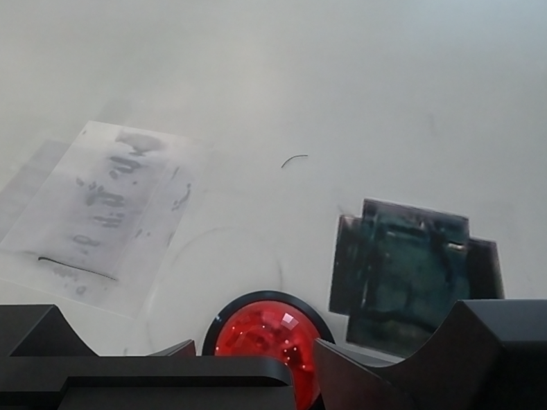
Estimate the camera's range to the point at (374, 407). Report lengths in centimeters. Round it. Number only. 8
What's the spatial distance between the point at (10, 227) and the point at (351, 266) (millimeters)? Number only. 361
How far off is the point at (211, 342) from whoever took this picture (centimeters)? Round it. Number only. 22
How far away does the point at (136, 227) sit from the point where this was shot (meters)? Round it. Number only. 0.31
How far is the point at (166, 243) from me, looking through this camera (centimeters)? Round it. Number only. 30
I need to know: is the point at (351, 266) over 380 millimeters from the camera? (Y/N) N.
